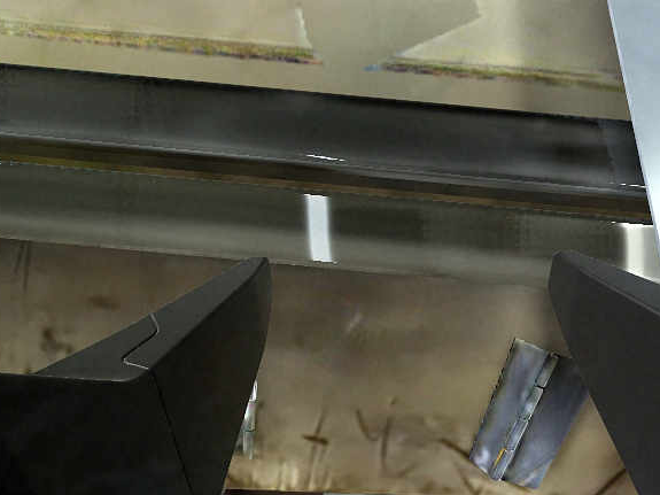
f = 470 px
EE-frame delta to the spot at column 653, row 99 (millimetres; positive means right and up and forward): (73, 32, 48)
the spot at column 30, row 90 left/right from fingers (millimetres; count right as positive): -114
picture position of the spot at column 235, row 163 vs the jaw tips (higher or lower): higher
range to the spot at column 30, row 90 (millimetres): 145
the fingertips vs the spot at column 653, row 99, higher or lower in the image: lower
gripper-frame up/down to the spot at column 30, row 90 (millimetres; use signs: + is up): 33
